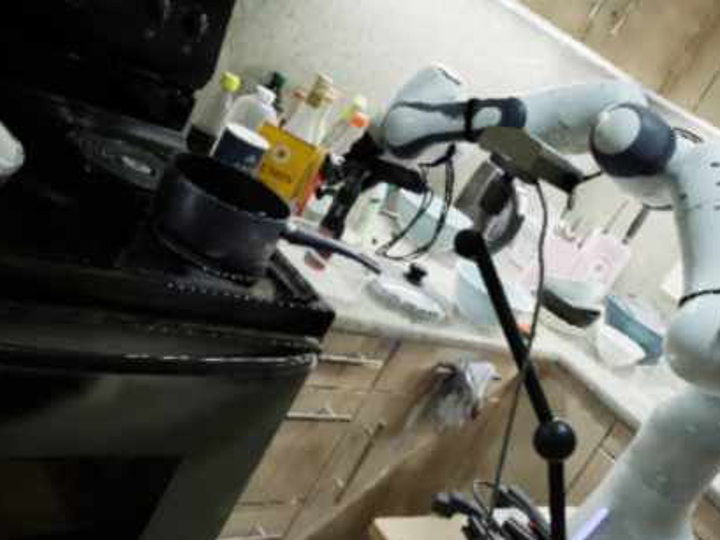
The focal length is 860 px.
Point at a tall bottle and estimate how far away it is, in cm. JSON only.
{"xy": [298, 127], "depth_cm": 165.7}
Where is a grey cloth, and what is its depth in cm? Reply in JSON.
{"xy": [449, 410], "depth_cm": 174.5}
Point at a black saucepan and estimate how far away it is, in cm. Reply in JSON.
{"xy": [196, 213], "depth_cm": 116.1}
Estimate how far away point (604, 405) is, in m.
1.837
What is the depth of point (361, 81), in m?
1.956
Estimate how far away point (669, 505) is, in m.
1.085
